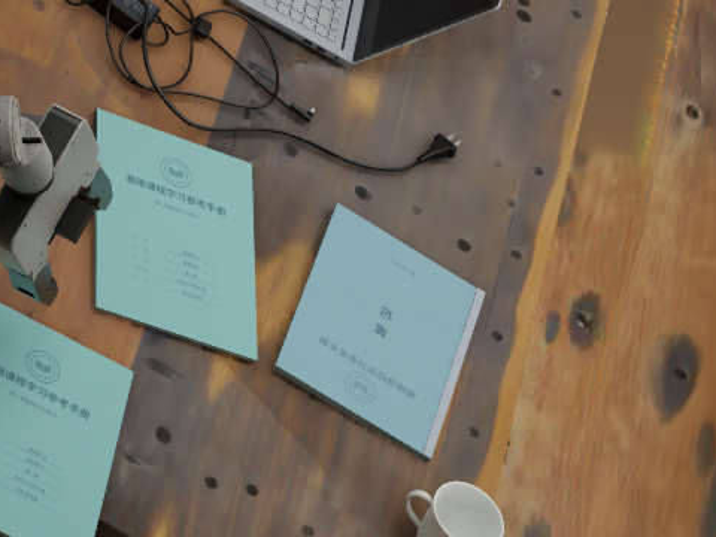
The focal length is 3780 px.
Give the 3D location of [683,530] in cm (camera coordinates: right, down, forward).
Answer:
(43.1, 34.6, 500.1)

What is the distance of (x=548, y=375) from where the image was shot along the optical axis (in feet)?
16.486

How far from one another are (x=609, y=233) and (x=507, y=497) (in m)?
0.558

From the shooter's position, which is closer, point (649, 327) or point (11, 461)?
point (11, 461)

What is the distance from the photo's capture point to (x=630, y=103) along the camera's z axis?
545.2 centimetres

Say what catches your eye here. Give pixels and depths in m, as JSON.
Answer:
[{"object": "light blue booklet", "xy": [384, 331], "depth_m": 4.417}, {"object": "light teal booklet", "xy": [35, 458], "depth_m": 4.022}]

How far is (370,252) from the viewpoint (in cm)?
448.5

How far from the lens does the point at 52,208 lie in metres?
3.826

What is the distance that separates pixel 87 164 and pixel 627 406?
4.575 feet

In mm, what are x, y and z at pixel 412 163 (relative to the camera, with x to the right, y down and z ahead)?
(67, -129, 4625)

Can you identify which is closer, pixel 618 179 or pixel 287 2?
pixel 287 2

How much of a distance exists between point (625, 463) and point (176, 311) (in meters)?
0.958

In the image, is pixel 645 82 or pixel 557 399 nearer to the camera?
pixel 557 399

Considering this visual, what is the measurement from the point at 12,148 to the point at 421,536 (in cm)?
86.0

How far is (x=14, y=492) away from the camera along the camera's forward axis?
13.055 feet

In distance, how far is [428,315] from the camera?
4.472 meters

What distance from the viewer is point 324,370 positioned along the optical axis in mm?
4329

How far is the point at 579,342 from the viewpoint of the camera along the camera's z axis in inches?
200.66
